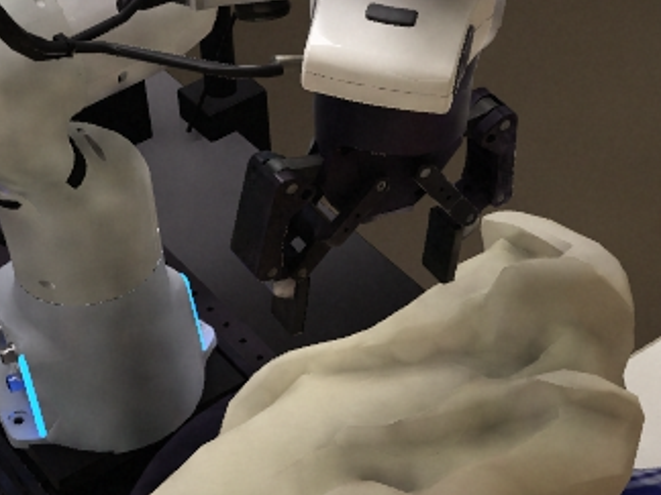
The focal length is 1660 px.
is point <392, 243> behind the cream lumpy mound at <500, 481> depth-wise
Write 1 for yes and 0 for no.
1
what depth is point <149, 108> at
1.667 m
Looking at this photo, is point <606, 318> or point <15, 343> farther from where the picture was taken?
point <15, 343>
Which sits closer to the camera, point <103, 353> or point <384, 1>, in this frame?
point <384, 1>
Is point <19, 210> less than 0.5 m from the camera? Write 1 for yes and 0 for no.
0
Measure how far the cream lumpy mound at <500, 481> and point <392, 243> are from each other.
1.997 m
